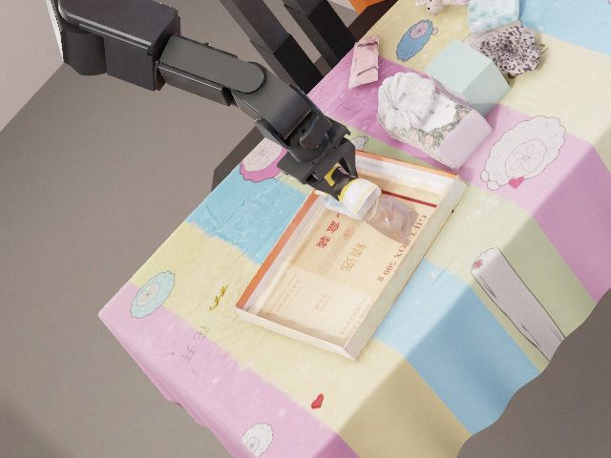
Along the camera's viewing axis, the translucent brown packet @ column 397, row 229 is 2.5 m out.
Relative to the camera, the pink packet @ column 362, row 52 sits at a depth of 2.8 m.
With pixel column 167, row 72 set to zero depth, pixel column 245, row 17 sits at 0.7 m.
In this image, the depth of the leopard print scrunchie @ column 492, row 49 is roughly 2.6 m.
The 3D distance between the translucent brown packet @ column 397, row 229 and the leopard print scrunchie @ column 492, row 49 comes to 0.3 m.
